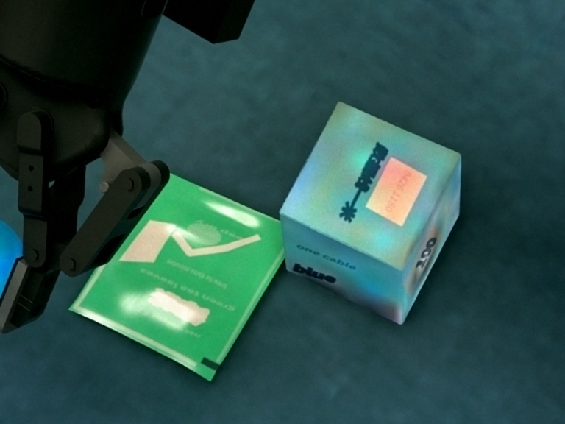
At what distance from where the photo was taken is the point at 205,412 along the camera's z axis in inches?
31.28

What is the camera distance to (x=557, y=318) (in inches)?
31.82

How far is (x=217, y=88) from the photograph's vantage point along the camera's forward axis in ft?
2.882

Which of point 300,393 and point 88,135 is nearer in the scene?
point 88,135

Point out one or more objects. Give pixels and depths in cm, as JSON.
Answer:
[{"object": "light blue box", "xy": [373, 239], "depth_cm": 76.5}]

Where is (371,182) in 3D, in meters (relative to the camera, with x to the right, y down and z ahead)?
(0.047, -0.015, 0.779)

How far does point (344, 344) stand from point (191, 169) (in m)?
0.139

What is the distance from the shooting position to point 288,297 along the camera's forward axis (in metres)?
0.821

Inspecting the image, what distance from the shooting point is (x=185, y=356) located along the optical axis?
31.55 inches

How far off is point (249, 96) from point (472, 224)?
0.153 metres

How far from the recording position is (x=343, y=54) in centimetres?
88.4

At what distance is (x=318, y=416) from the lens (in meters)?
0.791

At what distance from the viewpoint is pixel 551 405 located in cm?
78.8

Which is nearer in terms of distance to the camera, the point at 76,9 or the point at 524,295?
the point at 76,9

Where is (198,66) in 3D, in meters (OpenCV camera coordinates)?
(-0.050, -0.087, 0.885)

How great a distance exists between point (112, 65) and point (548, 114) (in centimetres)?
34.1

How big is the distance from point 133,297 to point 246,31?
185 mm

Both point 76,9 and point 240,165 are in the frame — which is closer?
point 76,9
